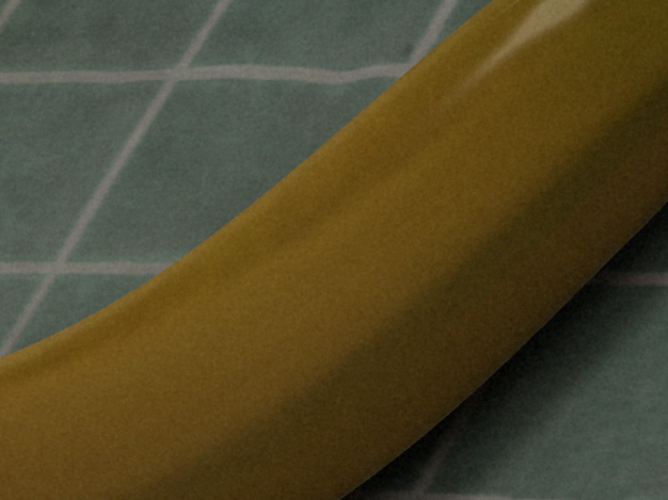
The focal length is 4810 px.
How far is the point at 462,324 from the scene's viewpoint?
24.94 inches

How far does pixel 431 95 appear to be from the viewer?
2.089ft

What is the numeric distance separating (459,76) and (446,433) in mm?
49

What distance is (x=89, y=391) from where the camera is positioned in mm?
632

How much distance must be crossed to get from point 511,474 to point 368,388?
0.076ft

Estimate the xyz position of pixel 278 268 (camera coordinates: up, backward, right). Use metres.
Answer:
(-0.002, -0.630, -0.007)

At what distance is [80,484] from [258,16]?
5.24 inches

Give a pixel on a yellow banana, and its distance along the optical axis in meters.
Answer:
(294, 378), 0.627 meters

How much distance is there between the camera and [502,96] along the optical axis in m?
0.635

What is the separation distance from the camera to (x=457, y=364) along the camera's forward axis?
637 millimetres

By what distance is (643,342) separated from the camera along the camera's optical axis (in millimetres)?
641

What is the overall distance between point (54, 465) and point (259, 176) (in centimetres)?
9.5

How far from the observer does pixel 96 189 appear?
73.3 cm

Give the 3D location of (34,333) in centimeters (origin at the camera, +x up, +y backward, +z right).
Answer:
(-1.2, -71.5, -4.5)

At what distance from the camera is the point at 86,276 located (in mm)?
719
